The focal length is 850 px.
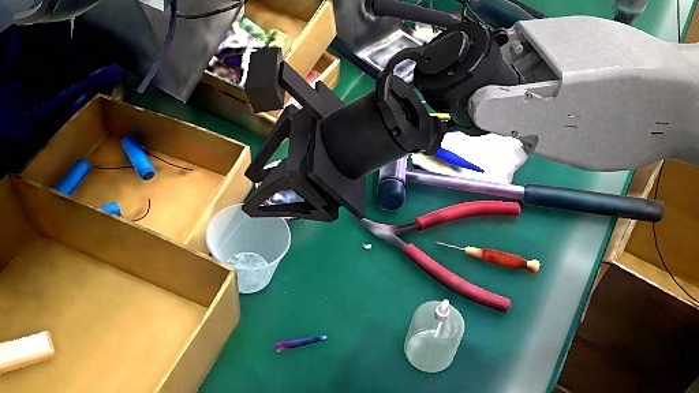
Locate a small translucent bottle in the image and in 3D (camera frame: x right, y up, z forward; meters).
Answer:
(425,332), at (0.064, -0.114, 0.717)

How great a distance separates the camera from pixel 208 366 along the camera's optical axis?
28.39 inches

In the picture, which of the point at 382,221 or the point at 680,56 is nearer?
the point at 680,56

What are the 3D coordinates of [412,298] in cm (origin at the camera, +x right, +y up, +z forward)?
(6.0, -9.6, 80.4)

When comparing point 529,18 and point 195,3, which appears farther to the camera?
point 529,18

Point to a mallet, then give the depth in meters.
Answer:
[559,198], 0.882 meters

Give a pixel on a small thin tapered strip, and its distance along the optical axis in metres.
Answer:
(280, 347), 0.749 metres

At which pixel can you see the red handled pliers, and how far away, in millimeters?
[466,289], 799 millimeters

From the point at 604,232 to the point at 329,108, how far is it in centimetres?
36.1

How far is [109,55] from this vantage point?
81.0 cm

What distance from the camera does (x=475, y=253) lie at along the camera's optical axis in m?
0.84

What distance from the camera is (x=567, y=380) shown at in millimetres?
1286

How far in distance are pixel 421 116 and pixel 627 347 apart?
63.4 cm

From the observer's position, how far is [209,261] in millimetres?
719

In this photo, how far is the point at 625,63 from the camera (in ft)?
1.97

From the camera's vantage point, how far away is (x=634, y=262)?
1444 millimetres

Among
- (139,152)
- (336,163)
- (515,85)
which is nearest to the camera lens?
(515,85)

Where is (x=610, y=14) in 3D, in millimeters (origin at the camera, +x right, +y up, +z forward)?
(352, 245, 1147)

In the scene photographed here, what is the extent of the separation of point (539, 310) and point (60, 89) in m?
0.56

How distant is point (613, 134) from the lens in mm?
624

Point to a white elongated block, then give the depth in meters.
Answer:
[37, 341], 0.712 meters

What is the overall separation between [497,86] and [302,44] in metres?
0.36
